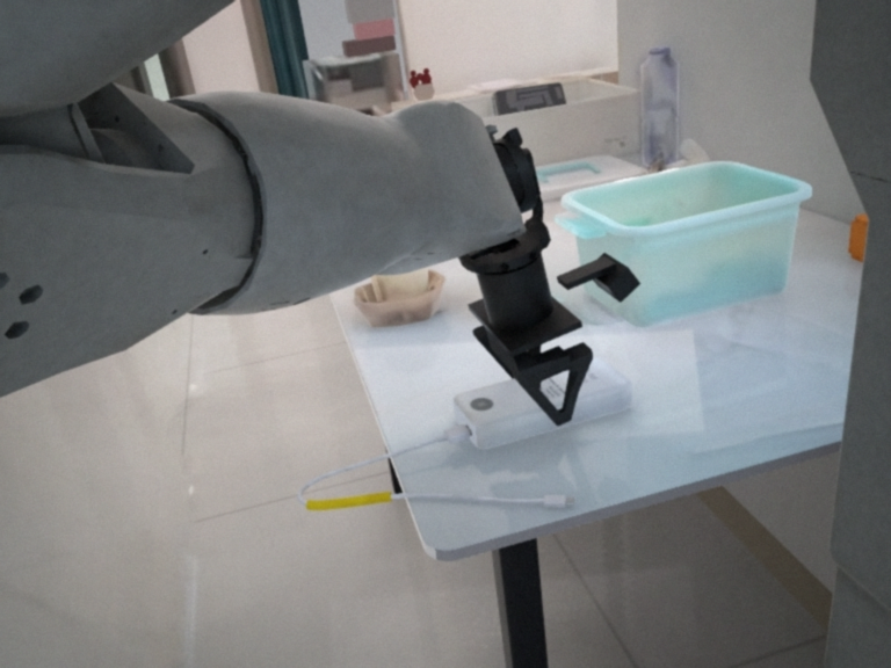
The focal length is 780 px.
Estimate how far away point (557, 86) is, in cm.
167.5
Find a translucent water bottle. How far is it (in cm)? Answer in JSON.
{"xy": [652, 77], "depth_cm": 136.5}
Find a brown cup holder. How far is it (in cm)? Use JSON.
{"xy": [421, 310], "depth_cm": 93.6}
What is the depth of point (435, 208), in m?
0.452
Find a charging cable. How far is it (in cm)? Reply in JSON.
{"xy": [357, 500], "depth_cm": 63.3}
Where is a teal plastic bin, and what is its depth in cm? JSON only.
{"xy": [723, 220], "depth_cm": 82.2}
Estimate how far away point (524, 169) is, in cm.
59.0
